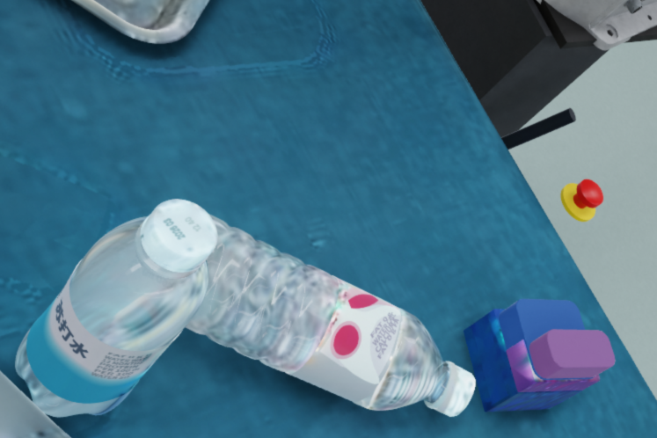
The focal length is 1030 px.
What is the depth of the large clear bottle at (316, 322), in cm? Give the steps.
True size: about 6.5 cm
Endpoints: (290, 375), (338, 278)
Size in pixels = sqrt((338 - 290)^2 + (375 - 278)^2) = 108 px
Distance from the camera = focal length * true size / size in pixels = 1030 * 6.5 / 108 = 62.0 cm
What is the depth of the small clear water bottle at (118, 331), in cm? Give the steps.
True size: about 5.5 cm
Endpoints: (63, 288), (155, 360)
Size in pixels = sqrt((155 - 63)^2 + (360 - 288)^2) = 117 px
Distance from the camera = focal length * true size / size in pixels = 1030 * 5.5 / 117 = 48.4 cm
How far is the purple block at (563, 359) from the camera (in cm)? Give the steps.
True size: about 7.2 cm
Endpoints: (509, 361), (614, 358)
Size in pixels = sqrt((614 - 509)^2 + (361 - 358)^2) = 105 px
Distance from the camera = focal length * true size / size in pixels = 1030 * 7.2 / 105 = 70.6 cm
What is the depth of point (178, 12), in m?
0.70
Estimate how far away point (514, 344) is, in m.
0.70
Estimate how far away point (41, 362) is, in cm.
50.9
